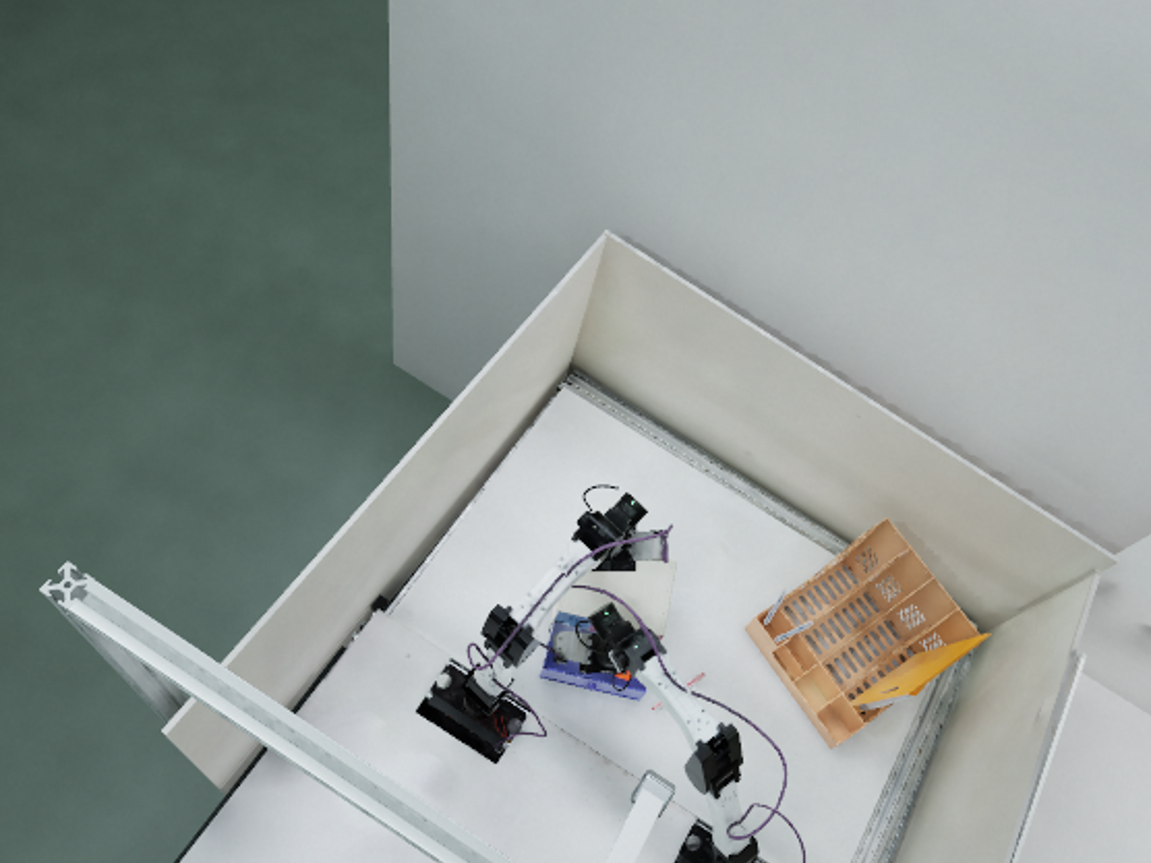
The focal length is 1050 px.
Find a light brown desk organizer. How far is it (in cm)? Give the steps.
Location: (806, 688)
Edge pixels: (787, 689), (933, 576)
Apparent span = √((933 − 787)² + (689 − 576)²) = 185 px
Actual span ≈ 40.9 cm
Depth = focal length × actual span / apparent span = 1050 × 40.9 / 185 = 232.1 cm
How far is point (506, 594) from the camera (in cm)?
233.7
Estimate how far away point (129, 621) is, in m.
1.171
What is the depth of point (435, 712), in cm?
221.6
